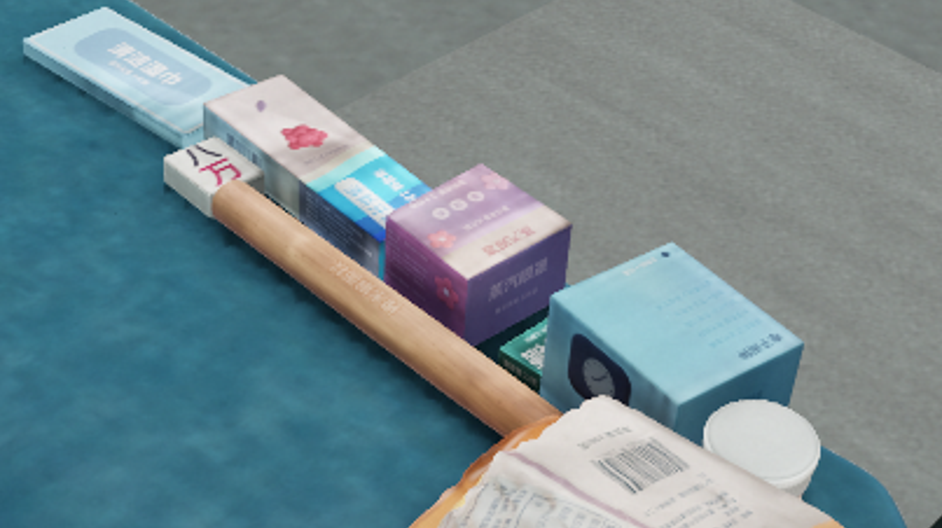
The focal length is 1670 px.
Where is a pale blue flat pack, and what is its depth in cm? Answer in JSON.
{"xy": [111, 68], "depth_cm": 97.1}
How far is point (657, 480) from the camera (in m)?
0.65
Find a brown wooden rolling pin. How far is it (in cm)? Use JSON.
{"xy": [419, 342], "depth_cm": 79.2}
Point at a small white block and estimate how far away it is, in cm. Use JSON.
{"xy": [206, 157], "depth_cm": 90.2}
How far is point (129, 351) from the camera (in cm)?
80.7
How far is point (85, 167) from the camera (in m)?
0.92
